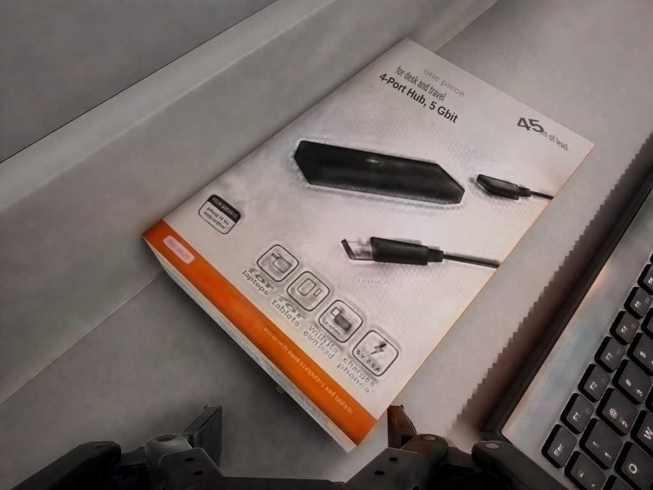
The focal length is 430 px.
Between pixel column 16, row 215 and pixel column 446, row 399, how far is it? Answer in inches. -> Roughly 7.8 inches.
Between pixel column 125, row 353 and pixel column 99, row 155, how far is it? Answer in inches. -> Roughly 4.3 inches.
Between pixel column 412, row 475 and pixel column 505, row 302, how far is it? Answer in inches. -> Roughly 6.2 inches.
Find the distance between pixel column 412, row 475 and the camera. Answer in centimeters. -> Estimated at 10.8 centimeters.
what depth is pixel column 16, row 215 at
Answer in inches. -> Somewhere near 5.1 inches.
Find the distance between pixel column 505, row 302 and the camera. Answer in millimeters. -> I'd estimate 242 millimeters.
